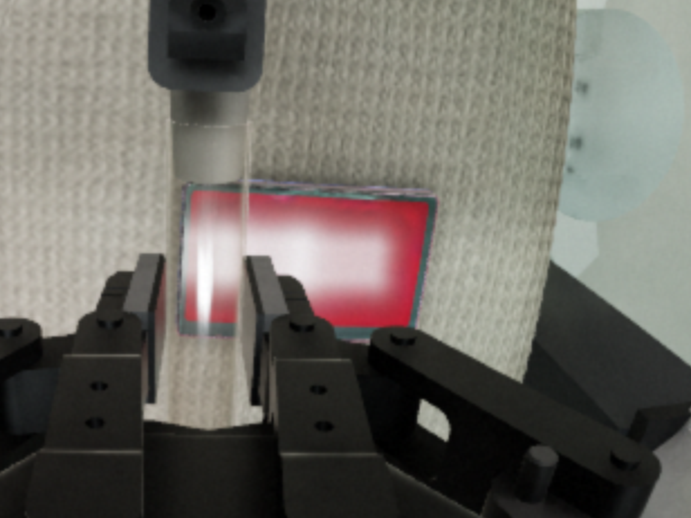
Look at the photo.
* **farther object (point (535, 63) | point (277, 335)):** Point (535, 63)
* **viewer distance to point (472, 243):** 0.334 meters
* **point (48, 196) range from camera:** 0.276 meters
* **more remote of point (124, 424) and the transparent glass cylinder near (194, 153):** The transparent glass cylinder near (194, 153)
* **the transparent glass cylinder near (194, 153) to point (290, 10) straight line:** 0.166 meters
